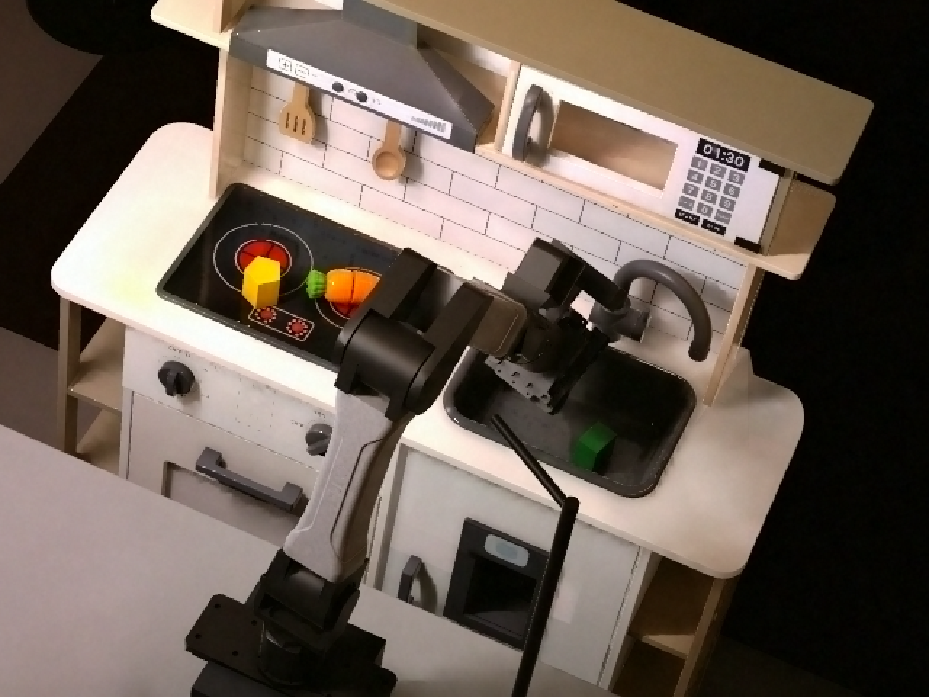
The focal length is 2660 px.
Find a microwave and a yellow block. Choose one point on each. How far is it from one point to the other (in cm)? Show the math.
Microwave: pixel (713, 196), depth ≈ 258.9 cm
Yellow block: pixel (266, 278), depth ≈ 280.6 cm
Offset in the image plane ≈ 45.7 cm
Depth offset = 280.6 − 258.9 = 21.7 cm
Straight-line distance = √(offset in the image plane² + depth offset²) = √(45.7² + 21.7²) = 50.6 cm
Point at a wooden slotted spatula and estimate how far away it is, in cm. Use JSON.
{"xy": [307, 132], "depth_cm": 287.0}
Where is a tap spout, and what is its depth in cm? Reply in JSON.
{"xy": [698, 310], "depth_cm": 275.2}
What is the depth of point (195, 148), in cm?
297.5
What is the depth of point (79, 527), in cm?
276.2
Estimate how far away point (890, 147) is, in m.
3.574
